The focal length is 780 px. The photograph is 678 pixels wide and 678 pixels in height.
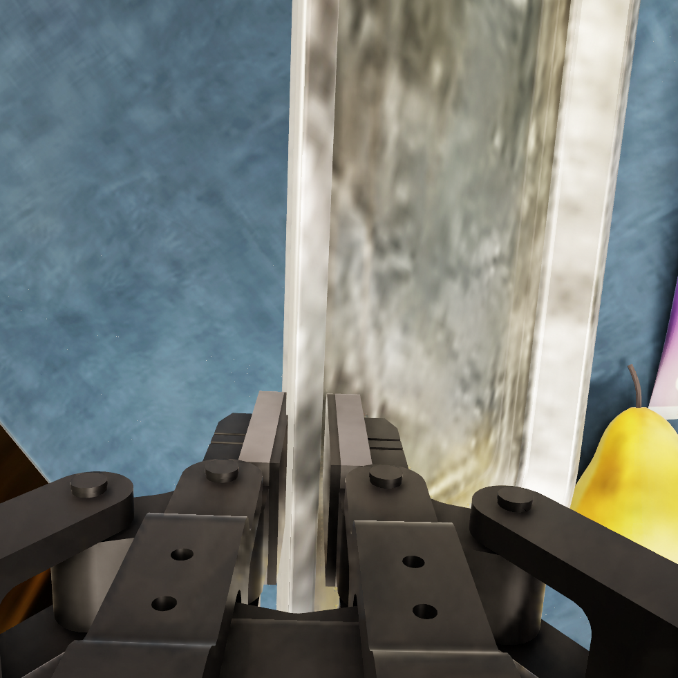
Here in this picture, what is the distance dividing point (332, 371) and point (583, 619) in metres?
0.324

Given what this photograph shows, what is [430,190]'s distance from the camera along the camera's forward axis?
202 mm

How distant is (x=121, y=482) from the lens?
112mm

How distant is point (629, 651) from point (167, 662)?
0.181ft

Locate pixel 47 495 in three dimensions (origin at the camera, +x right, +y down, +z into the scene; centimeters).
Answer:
(-4.0, 2.2, 10.7)

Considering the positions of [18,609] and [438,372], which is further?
[18,609]

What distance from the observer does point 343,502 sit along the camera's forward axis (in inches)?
4.69

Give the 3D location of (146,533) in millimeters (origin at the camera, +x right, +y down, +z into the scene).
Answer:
(-22, 22, 89)

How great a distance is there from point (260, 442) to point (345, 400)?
1.04 inches

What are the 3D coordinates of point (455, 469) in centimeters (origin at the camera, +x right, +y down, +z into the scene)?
(3.7, 4.2, 24.8)

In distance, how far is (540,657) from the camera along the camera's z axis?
0.355 feet

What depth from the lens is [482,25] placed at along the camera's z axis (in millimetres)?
209

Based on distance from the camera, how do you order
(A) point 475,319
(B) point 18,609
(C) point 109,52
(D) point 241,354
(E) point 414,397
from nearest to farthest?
(E) point 414,397
(A) point 475,319
(C) point 109,52
(D) point 241,354
(B) point 18,609

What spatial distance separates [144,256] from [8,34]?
0.112m

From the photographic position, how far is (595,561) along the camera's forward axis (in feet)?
0.317

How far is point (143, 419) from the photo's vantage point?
1.295 ft

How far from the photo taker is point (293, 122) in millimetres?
150

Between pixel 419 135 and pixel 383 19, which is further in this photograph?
pixel 419 135

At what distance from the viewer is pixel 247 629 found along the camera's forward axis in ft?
0.270

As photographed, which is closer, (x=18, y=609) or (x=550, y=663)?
(x=550, y=663)

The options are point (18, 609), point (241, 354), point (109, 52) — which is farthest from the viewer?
point (18, 609)

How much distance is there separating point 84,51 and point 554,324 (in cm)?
23.7

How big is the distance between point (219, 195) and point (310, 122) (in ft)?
0.799
